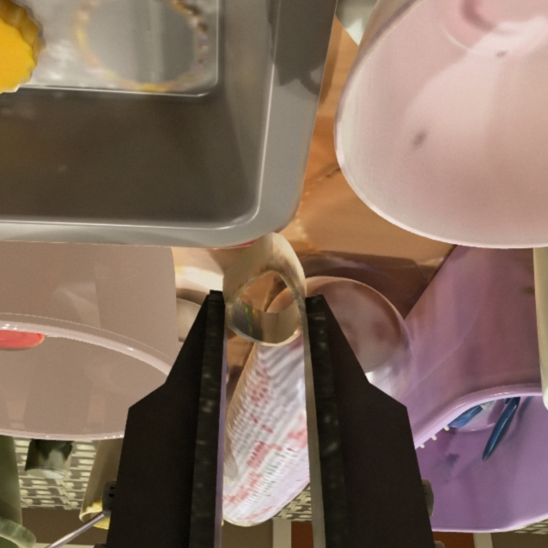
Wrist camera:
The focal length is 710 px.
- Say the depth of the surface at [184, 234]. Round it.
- 23 cm
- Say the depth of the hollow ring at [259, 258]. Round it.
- 12 cm
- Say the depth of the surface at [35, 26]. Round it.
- 21 cm
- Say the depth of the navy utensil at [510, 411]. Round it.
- 47 cm
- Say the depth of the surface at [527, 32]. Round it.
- 16 cm
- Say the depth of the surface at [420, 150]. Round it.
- 16 cm
